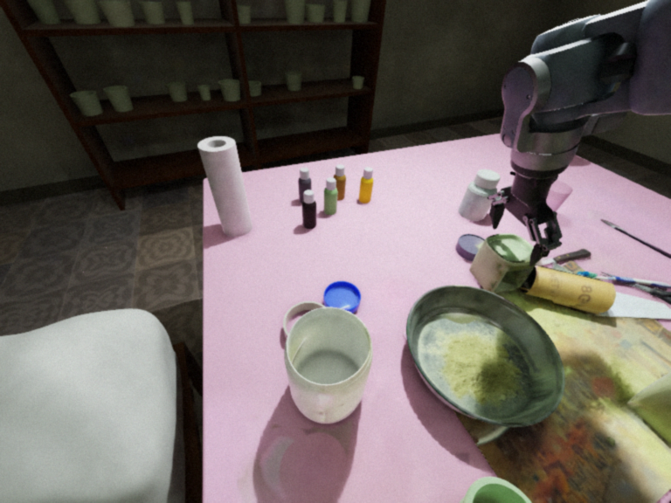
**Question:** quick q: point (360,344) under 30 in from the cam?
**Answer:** Yes

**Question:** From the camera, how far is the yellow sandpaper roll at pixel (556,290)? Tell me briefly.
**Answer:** Roughly 20.9 in from the viewpoint.

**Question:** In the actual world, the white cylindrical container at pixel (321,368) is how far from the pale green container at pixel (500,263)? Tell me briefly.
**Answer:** Around 14.4 in, point to point.

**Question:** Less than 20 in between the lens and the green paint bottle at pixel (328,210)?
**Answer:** No

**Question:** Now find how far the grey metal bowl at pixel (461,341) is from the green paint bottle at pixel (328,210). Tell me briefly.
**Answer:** Best guess: 16.5 in.

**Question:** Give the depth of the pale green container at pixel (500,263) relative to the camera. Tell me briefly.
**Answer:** Looks like 20.6 in.

